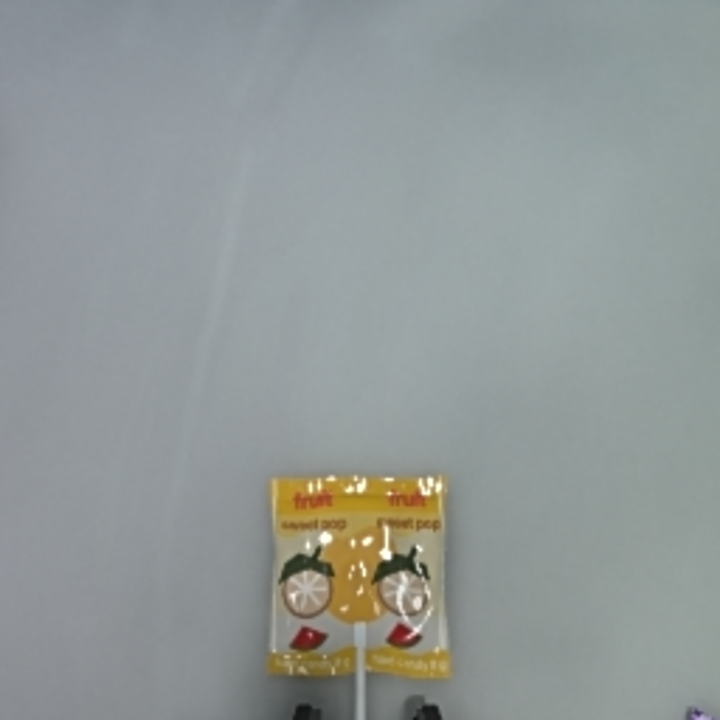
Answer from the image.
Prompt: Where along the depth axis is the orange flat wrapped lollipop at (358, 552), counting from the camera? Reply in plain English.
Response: I'd say 0.210 meters.

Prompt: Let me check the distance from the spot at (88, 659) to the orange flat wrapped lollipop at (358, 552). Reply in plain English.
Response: Just about 0.092 meters.

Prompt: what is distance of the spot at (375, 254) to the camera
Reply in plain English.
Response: Depth: 0.236 meters.

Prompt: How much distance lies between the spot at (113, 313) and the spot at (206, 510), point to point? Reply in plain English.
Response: Looks like 0.077 meters.

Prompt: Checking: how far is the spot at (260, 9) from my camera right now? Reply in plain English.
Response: Roughly 0.254 meters from the viewpoint.

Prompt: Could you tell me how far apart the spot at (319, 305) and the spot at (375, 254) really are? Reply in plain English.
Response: Roughly 0.028 meters in a straight line.

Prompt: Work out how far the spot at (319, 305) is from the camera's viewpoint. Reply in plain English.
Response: About 0.233 meters.

